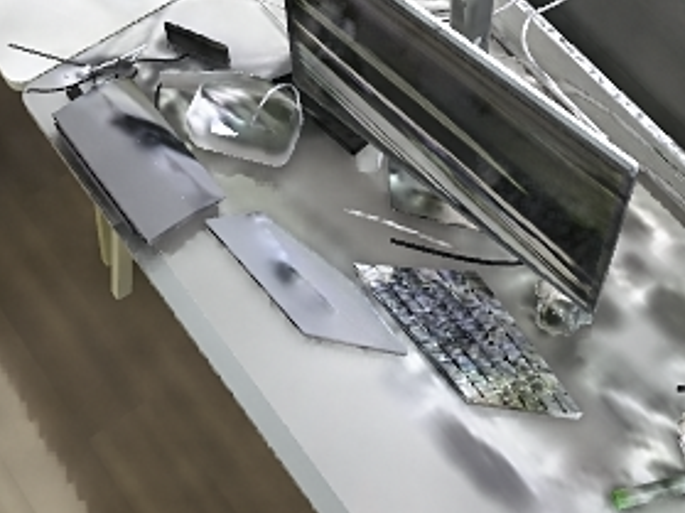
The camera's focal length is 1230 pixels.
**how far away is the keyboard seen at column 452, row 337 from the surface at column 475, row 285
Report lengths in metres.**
0.09m

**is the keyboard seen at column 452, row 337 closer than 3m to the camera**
Yes

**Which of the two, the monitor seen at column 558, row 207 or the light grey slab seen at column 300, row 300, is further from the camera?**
The light grey slab

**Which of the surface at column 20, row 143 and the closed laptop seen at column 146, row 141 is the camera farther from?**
The surface at column 20, row 143

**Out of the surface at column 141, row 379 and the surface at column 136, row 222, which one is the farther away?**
The surface at column 141, row 379

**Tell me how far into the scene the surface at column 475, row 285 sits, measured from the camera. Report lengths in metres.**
1.86m

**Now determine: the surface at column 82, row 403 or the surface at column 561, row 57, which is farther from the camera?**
The surface at column 82, row 403

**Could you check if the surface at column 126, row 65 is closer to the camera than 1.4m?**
No

